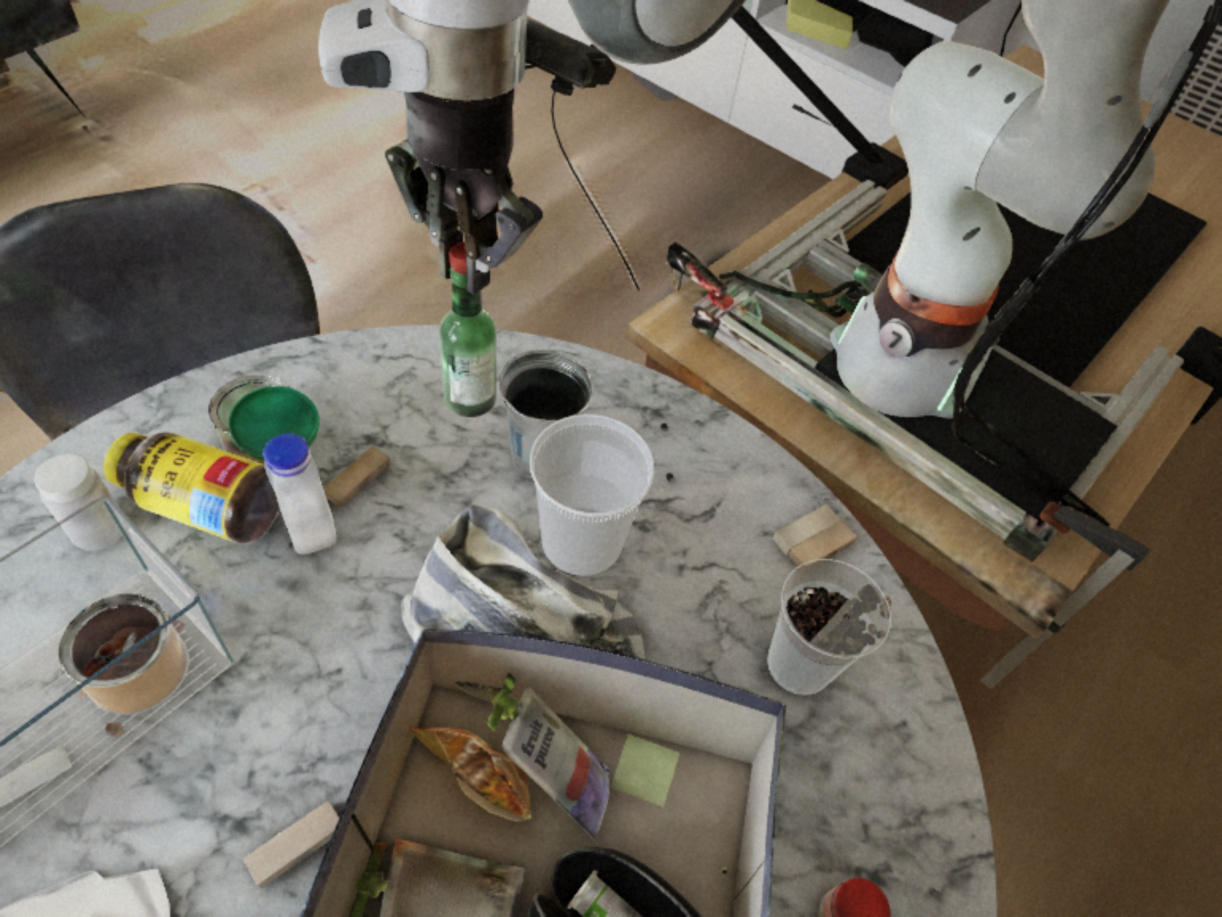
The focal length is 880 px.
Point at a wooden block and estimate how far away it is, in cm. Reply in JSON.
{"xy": [361, 478], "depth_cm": 93.7}
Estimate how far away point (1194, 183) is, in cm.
149.1
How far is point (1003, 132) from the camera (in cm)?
80.0
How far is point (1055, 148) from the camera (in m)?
0.770
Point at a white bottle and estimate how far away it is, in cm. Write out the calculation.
Location: (299, 505)
Edges: (280, 510), (325, 495)
Size in the image = √((325 − 280)² + (510 − 495)²) = 47 px
True size ≈ 4.2 cm
Distance = focal length × true size / size in the image = 880 × 4.2 / 47 = 78.6 cm
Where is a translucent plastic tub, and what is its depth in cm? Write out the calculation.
Location: (610, 479)
Edges: (549, 560), (613, 418)
Size in the image = √((613 − 549)² + (560 − 418)²) = 156 px
True size ≈ 16.2 cm
Distance = focal length × true size / size in the image = 880 × 16.2 / 156 = 91.4 cm
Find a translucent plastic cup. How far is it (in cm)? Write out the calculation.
Location: (836, 640)
Edges: (778, 618), (882, 641)
Size in the image = √((882 − 778)² + (641 − 618)²) = 107 px
True size ≈ 9.1 cm
Distance = focal length × true size / size in the image = 880 × 9.1 / 107 = 74.8 cm
